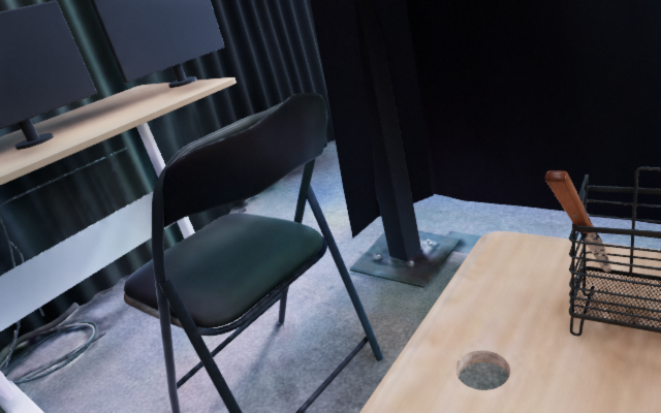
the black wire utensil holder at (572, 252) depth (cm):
44.8
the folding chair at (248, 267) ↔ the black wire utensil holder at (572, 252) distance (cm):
76.4
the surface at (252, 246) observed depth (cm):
116.5
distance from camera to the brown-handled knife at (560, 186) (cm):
38.3
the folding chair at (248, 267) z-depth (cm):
109.1
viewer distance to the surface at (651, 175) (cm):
129.4
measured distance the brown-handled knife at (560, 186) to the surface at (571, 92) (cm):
108.2
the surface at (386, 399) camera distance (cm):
47.2
